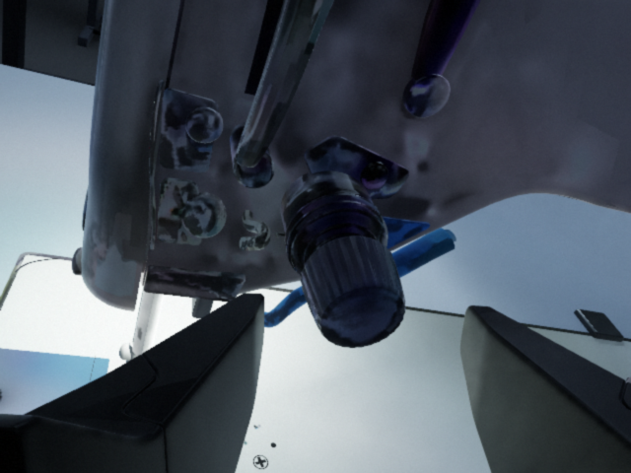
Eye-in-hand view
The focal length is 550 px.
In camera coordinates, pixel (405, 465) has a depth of 23.8 centimetres.
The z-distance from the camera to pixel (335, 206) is 12.6 centimetres.
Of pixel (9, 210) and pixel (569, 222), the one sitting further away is pixel (569, 222).
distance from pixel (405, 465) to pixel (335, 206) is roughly 15.8 centimetres
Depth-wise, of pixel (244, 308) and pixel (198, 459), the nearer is pixel (198, 459).
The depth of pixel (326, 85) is 12.6 centimetres.
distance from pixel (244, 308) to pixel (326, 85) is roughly 5.8 centimetres
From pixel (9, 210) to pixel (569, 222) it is 47.8 centimetres.
